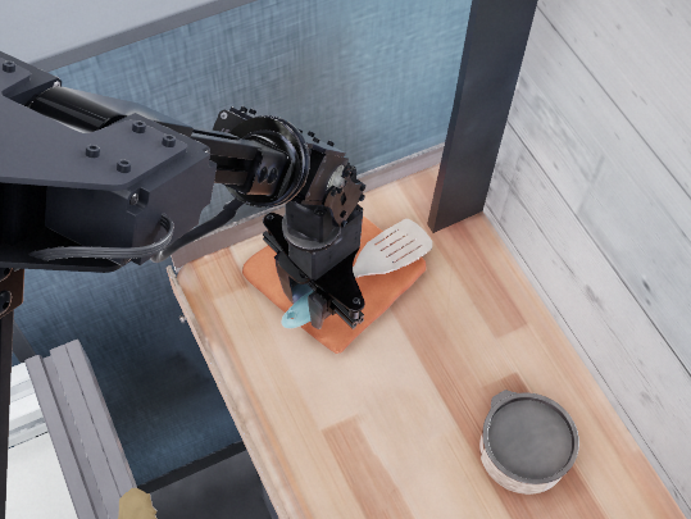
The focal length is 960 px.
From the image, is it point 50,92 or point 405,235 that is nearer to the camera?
point 50,92

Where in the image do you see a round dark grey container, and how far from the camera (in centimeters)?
(536, 453), 66.7 centimeters

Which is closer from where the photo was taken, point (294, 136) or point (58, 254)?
point (58, 254)

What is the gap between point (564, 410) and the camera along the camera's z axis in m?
0.68

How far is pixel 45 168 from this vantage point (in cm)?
28.5

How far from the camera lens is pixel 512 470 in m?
0.66

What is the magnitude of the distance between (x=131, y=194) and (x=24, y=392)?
43.1cm

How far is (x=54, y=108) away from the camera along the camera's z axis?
1.066 ft

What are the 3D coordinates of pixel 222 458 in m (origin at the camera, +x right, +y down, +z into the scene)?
(-0.158, 0.255, 1.223)

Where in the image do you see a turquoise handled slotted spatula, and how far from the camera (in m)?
[385, 264], 0.739 m

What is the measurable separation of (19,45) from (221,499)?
77.5 cm

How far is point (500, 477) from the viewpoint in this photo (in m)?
0.67

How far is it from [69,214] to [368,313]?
0.45 meters

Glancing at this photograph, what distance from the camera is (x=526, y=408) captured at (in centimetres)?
68.4

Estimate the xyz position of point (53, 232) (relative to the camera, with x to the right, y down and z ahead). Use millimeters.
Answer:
(-96, -9, 311)

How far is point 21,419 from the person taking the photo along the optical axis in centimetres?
65.3

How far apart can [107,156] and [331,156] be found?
0.852 feet

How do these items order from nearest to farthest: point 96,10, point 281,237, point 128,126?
point 128,126 < point 96,10 < point 281,237

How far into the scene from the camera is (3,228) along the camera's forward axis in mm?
297
